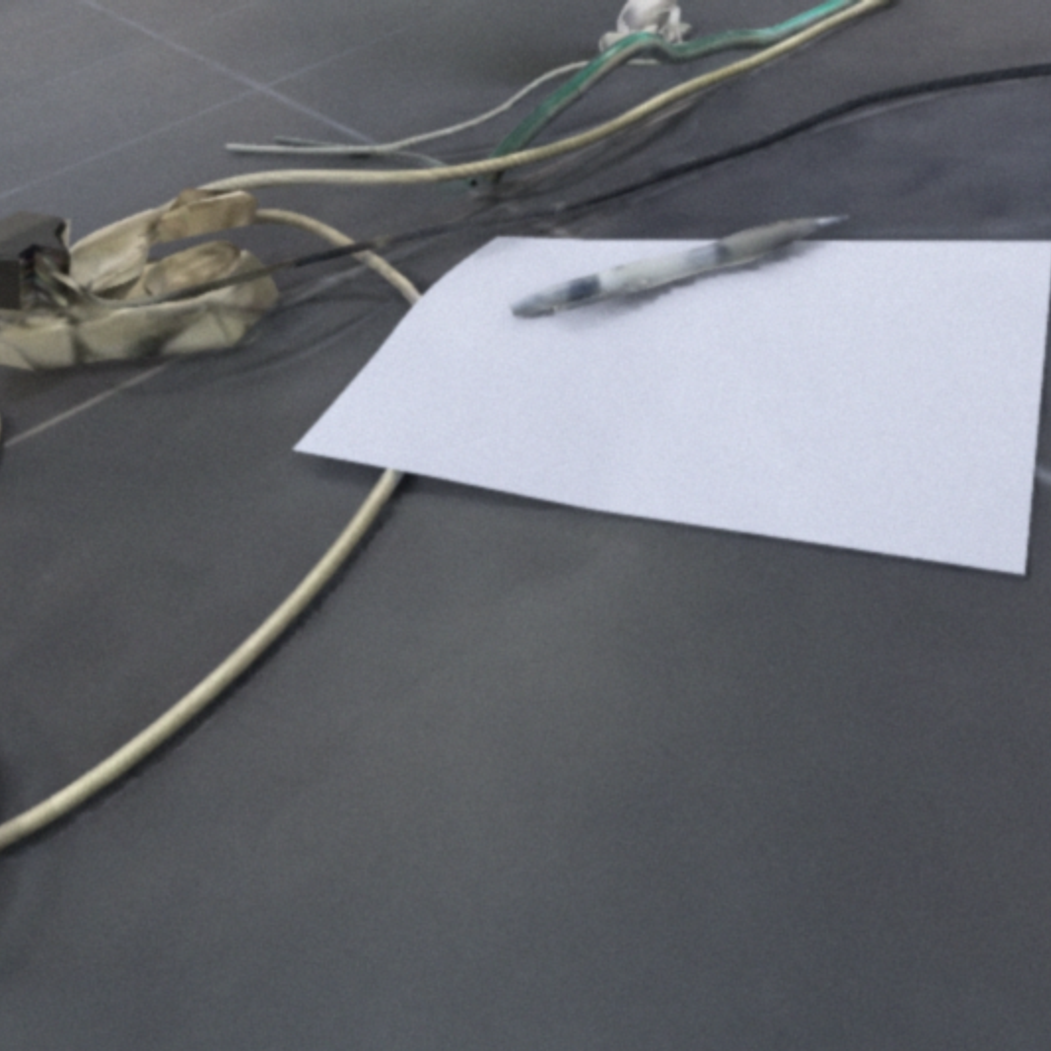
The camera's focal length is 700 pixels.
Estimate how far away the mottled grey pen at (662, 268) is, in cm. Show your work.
Physical size ≈ 14.6 cm
Edge pixels: (510, 310), (847, 218)
Size in the image = √((847 − 510)² + (310 − 218)²) = 349 px
Depth = focal length × physical size ÷ size in the image = 700 × 14.6 ÷ 349 = 29.3 cm
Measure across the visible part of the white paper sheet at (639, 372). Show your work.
Physical size ≈ 23.9 cm
Edge pixels: (378, 349), (1038, 408)
Size in the image = √((1038 − 378)² + (408 − 349)²) = 663 px
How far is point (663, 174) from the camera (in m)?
0.355
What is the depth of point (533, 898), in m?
0.156
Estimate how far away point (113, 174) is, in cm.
56.2
